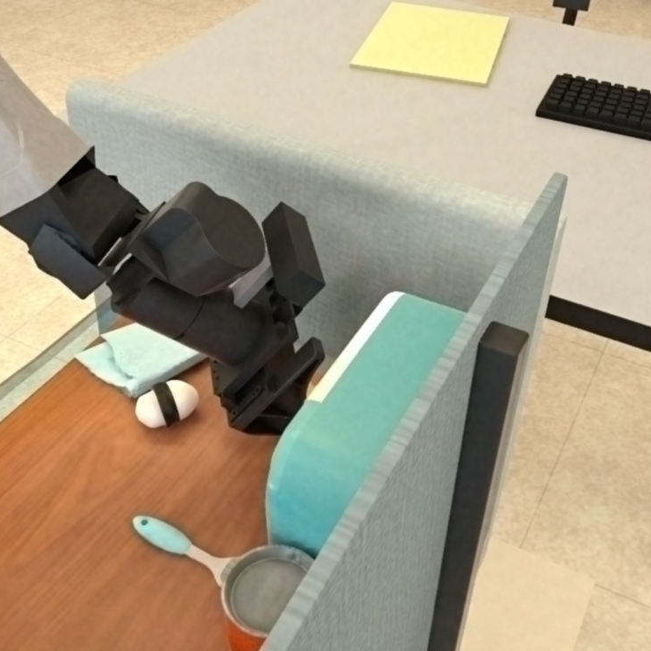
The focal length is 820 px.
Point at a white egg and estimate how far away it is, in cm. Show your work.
Pixel: (178, 395)
Edge pixels: (145, 425), (186, 383)
Size in the image = √((186 - 145)² + (425 - 383)²) = 59 px
Physical size ≈ 5.0 cm
Distance from the camera = focal length · physical size / size in the image = 820 · 5.0 / 59 = 69.5 cm
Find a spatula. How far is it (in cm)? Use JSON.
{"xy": [174, 537], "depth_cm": 63.4}
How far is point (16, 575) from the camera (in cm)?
61.3
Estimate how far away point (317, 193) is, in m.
0.734
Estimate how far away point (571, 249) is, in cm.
91.0
